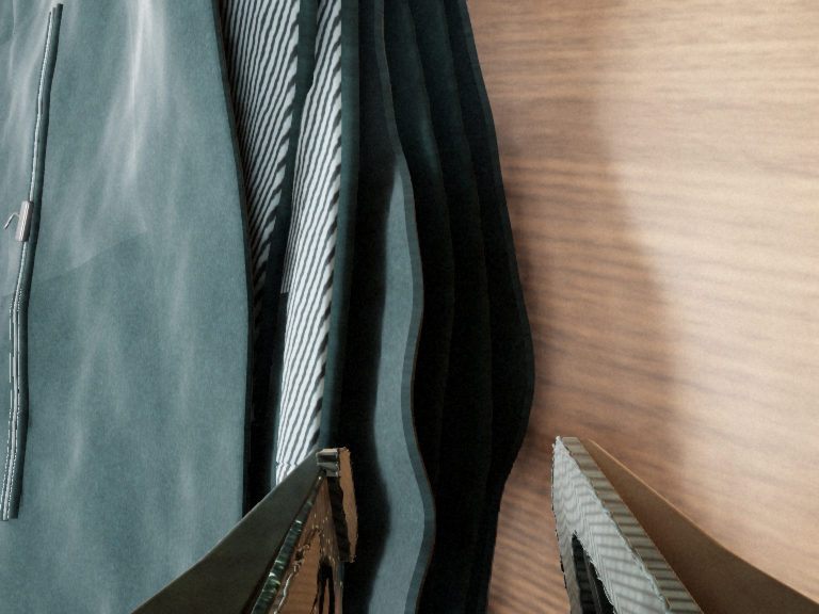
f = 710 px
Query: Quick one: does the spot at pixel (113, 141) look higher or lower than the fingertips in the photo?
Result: higher
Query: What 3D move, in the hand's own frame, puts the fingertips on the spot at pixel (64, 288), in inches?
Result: 3.5 in to the left, 0.4 in down, 3.1 in forward
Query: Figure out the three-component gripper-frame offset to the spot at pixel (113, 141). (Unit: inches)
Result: 2.9 in to the left, 1.0 in up, 3.3 in forward
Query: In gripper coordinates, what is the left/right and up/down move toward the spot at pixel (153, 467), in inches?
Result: 2.3 in to the left, 1.1 in down
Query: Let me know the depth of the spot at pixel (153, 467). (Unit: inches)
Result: 5.7 in
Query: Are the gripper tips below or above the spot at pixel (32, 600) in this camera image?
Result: above
